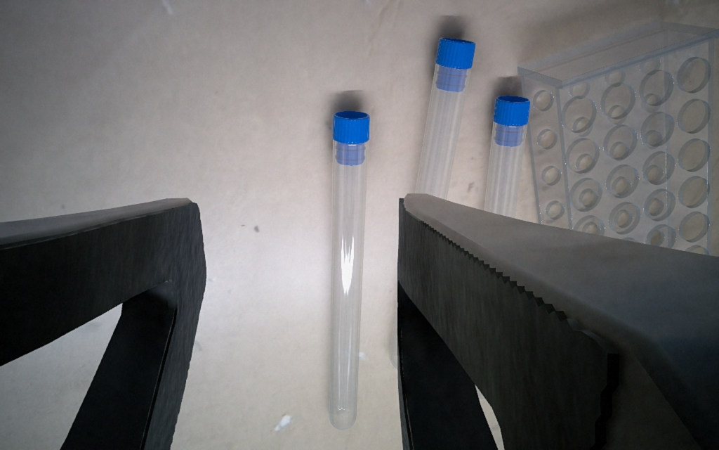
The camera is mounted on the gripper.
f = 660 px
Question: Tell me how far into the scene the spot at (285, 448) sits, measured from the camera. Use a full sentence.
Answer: From the lens, the spot at (285, 448) is about 33.8 cm away.

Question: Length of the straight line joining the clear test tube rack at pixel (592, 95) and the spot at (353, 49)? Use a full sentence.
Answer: Taking depth into account, the clear test tube rack at pixel (592, 95) and the spot at (353, 49) are 10.2 cm apart.

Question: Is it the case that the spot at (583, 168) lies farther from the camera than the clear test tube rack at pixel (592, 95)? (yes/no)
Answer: Yes.

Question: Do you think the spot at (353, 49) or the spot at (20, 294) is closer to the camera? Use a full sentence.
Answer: Out of the spot at (353, 49) and the spot at (20, 294), closest to the camera is the spot at (20, 294).

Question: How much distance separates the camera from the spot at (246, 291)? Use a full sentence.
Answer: From where the picture was taken, the spot at (246, 291) is about 29.8 cm away.

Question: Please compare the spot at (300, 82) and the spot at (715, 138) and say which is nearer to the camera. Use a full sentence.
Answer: When the spot at (300, 82) and the spot at (715, 138) are compared by distance to the camera, the closer is the spot at (300, 82).

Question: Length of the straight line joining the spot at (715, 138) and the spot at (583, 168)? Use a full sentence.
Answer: The direct distance between the spot at (715, 138) and the spot at (583, 168) works out to 7.9 cm.

